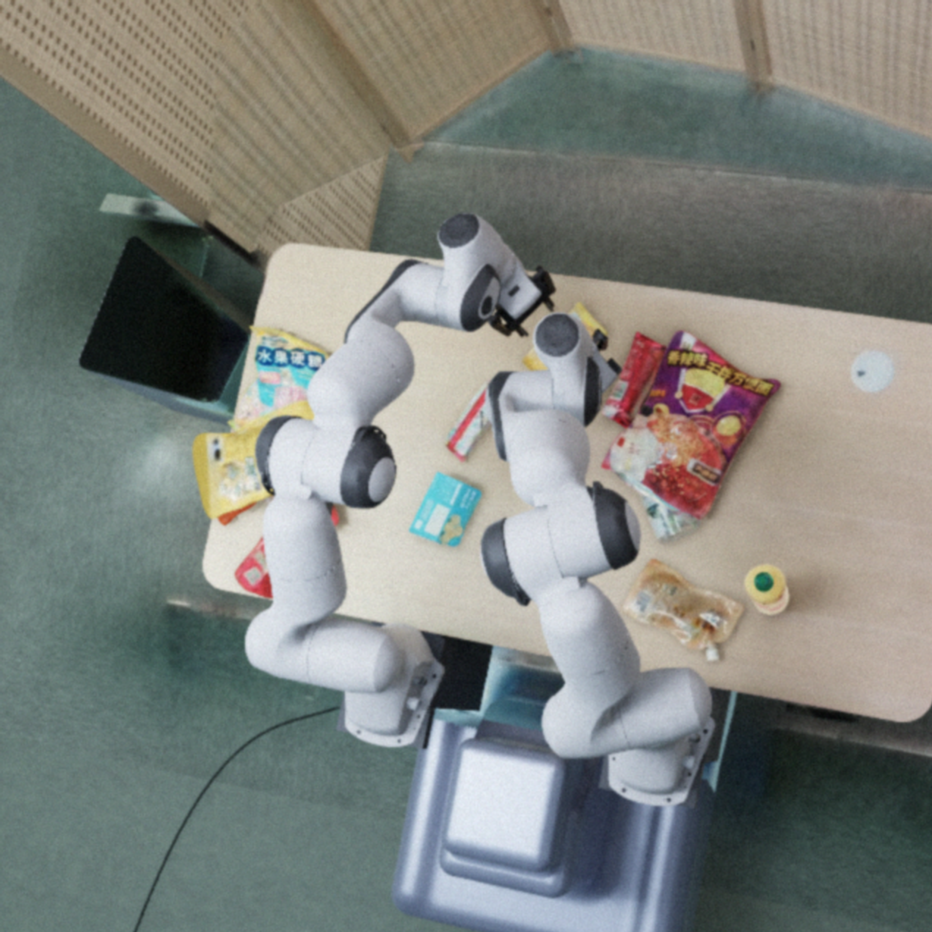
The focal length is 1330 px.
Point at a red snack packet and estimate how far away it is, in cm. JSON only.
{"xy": [633, 395], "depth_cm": 240.0}
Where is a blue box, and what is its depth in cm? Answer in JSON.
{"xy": [457, 502], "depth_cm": 243.4}
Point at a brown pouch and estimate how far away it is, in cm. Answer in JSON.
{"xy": [696, 608], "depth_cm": 232.3}
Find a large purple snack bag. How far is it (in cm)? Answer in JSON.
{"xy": [693, 430], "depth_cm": 233.9}
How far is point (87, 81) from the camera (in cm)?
217.8
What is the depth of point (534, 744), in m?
2.518
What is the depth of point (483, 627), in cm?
242.8
